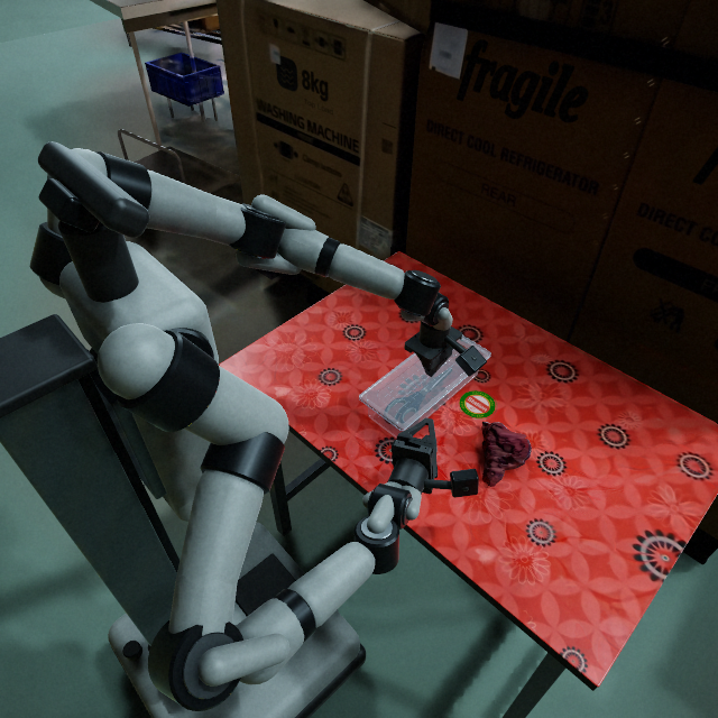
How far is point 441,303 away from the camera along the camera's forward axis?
0.98m

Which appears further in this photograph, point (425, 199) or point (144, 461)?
point (425, 199)

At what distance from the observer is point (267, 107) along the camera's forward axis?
2065mm

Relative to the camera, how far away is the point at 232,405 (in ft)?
2.10

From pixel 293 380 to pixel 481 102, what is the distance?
86.0 centimetres

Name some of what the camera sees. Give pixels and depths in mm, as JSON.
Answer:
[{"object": "round green sticker", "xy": [473, 403], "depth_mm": 1199}, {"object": "dark red cloth", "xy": [513, 450], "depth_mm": 1074}]

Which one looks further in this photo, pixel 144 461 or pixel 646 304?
pixel 646 304

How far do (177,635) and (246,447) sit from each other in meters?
0.21

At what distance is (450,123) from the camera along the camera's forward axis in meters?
1.55

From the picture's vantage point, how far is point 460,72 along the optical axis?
1.45 metres

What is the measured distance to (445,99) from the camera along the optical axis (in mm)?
1522

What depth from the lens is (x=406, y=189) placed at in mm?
1898

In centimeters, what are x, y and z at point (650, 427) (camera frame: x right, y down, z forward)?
(58.9, 14.0, 115.5)

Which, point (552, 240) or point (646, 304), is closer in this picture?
point (646, 304)

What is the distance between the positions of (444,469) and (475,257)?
855mm

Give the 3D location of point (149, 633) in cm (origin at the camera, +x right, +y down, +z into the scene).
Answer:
(-38.6, 50.6, 105.3)

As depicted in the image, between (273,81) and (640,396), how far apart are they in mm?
1566

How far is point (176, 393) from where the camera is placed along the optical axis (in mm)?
576
